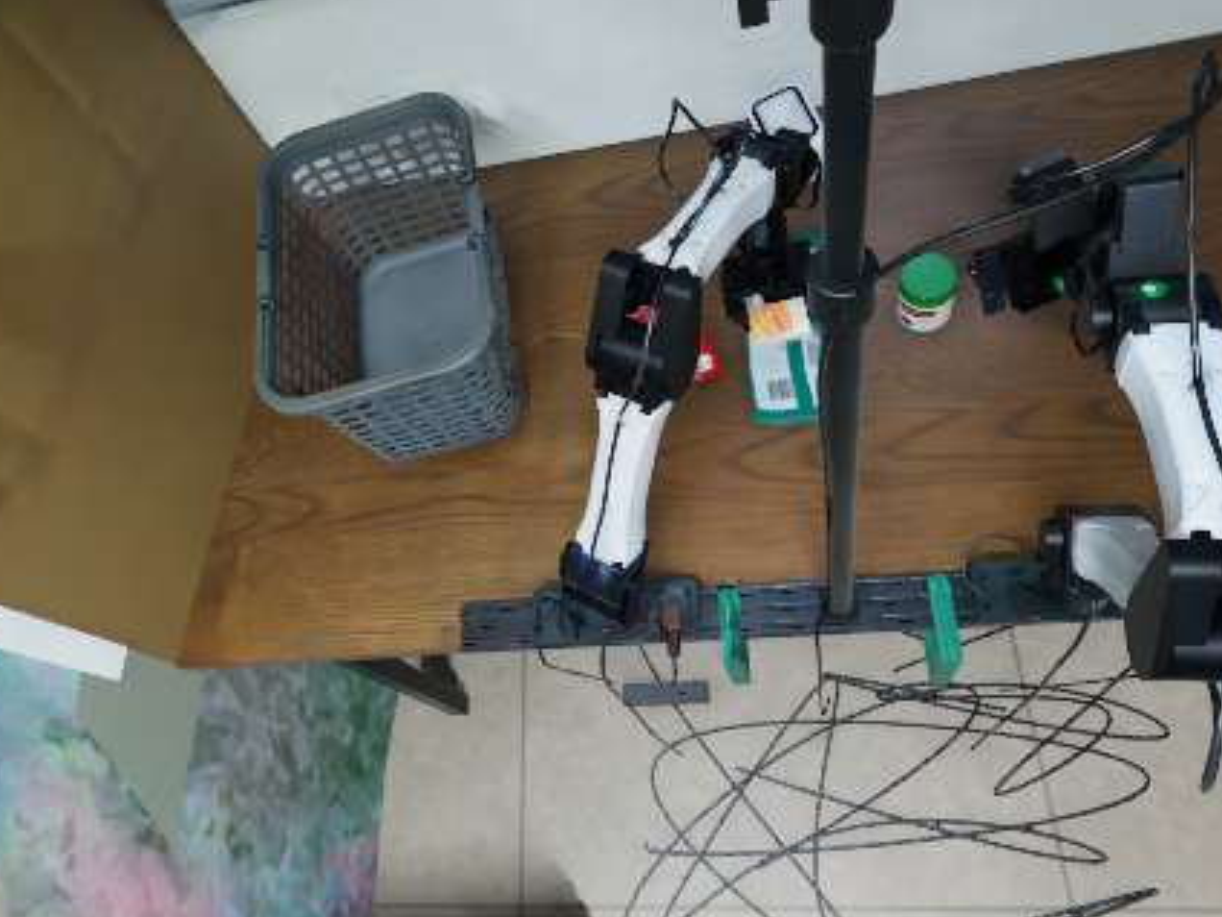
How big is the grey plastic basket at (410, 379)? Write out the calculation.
True size ~ 46.8 cm
Edge pixels: (348, 115), (399, 461)
Size in pixels = sqrt((399 - 348)**2 + (461 - 115)**2) = 350 px
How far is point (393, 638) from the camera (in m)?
1.191
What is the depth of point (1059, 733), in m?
1.592
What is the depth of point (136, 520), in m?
1.192
